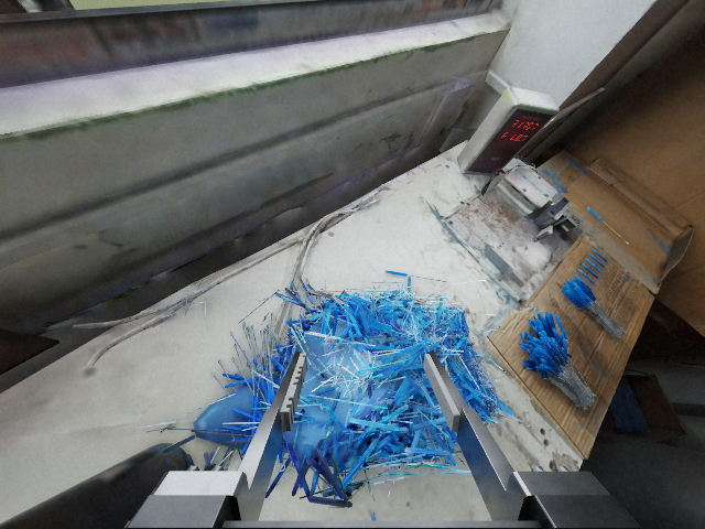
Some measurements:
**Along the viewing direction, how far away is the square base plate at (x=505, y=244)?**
20.2 inches

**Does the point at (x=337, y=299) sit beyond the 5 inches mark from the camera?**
yes

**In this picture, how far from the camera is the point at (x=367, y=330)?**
9.9 inches

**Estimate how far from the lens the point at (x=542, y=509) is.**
2.4 inches

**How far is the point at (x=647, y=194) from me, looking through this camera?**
26.2 inches

